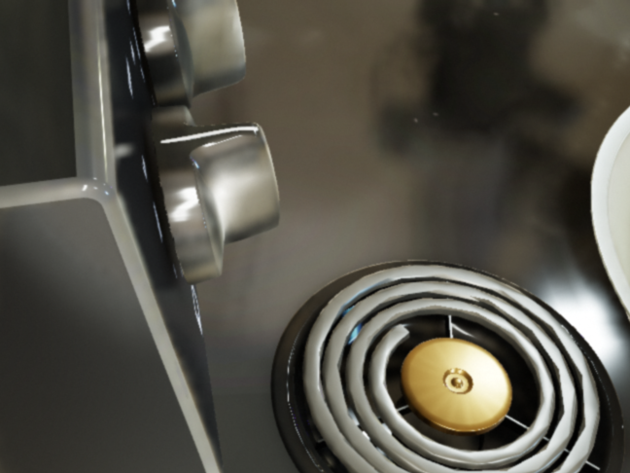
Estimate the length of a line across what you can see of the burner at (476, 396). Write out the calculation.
Real size: about 14.7 cm
Edge pixels: (305, 396), (597, 396)
Apparent size = 597 - 305 = 292 px
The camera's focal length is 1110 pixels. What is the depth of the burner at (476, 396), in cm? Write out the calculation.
Depth = focal length * real size / apparent size = 1110 * 14.7 / 292 = 55.9 cm
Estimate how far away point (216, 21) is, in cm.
34.7
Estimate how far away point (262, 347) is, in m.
0.556
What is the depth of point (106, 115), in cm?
22.8
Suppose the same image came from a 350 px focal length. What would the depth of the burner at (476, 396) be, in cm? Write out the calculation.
Depth = focal length * real size / apparent size = 350 * 14.7 / 292 = 17.6 cm
